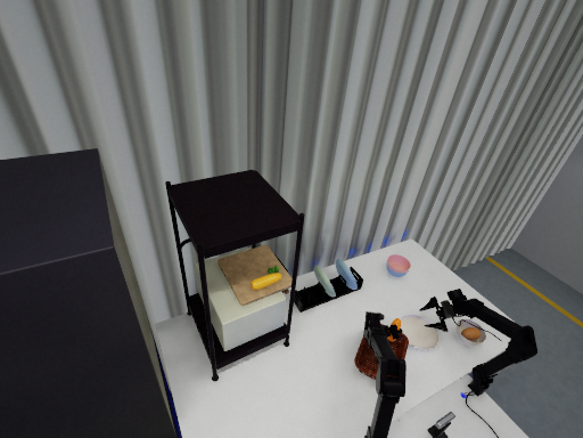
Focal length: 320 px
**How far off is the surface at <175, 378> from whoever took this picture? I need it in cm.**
About 141 cm

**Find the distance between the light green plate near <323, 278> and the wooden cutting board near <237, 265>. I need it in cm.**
About 48 cm

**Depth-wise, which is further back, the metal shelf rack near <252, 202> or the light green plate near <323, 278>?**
The light green plate

